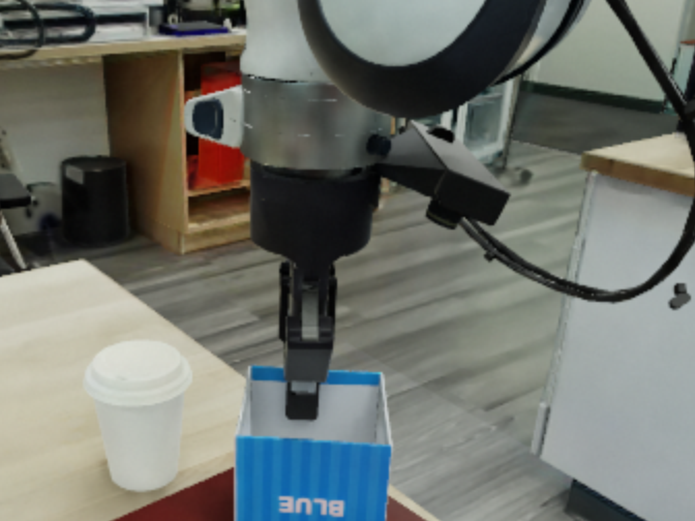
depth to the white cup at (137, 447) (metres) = 0.576
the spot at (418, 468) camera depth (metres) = 2.127
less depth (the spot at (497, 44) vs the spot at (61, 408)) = spot at (497, 44)
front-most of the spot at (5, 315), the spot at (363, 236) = spot at (363, 236)
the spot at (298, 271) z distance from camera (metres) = 0.468
